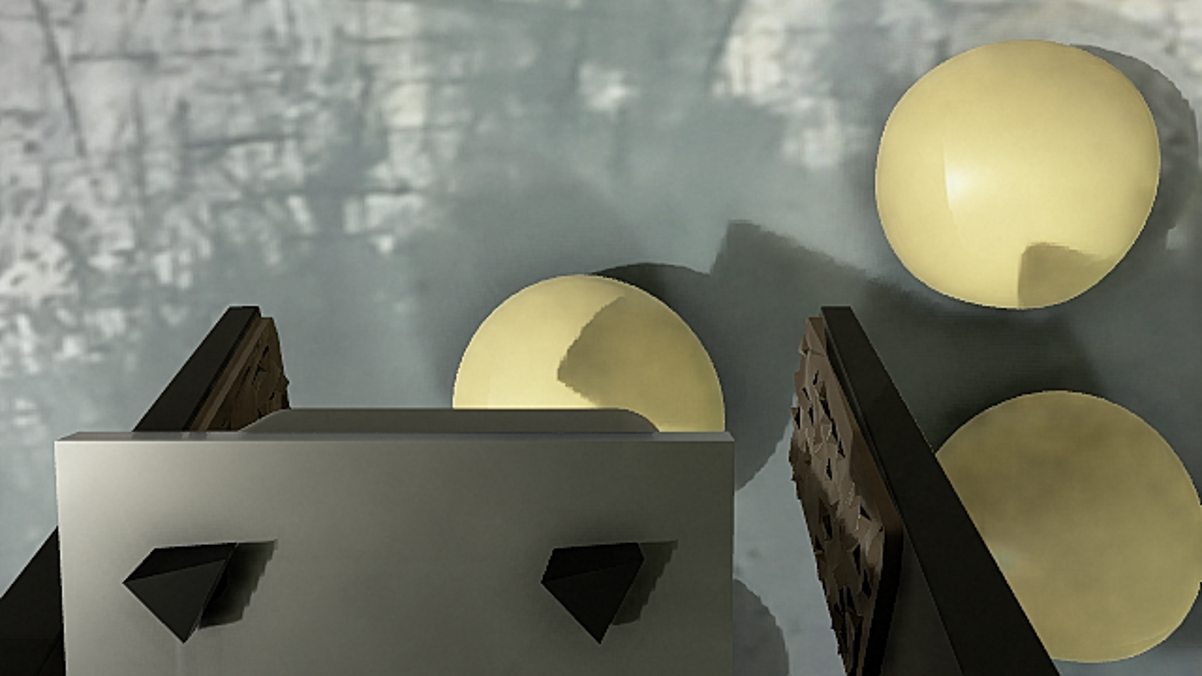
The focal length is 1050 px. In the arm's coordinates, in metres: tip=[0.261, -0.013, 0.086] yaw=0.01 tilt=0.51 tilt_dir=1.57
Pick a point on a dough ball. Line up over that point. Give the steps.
Dough ball: at (990, 128)
Going straight down, the gripper lands at: (558, 373)
Offset right in the picture ~ 0.085 m
Offset up in the picture ~ 0.048 m
Picture right, in the arm's axes = (cos(yaw), sin(yaw)) = (cos(0.01), sin(0.01)) = (1.000, 0.010)
Picture up, in the arm's axes = (-sin(yaw), cos(yaw)) = (-0.010, 1.000)
Move = offset right * picture right + offset up * picture up = 0.085 * (1.000, 0.010) + 0.048 * (-0.010, 1.000) = (0.085, 0.049) m
Goal = tip + move = (0.261, -0.013) + (0.085, 0.049) = (0.346, 0.036) m
Distance to move = sqrt(0.085**2 + 0.049**2) = 0.098 m
Already lined up (within 0.02 m)? 0.098 >= 0.02, so no
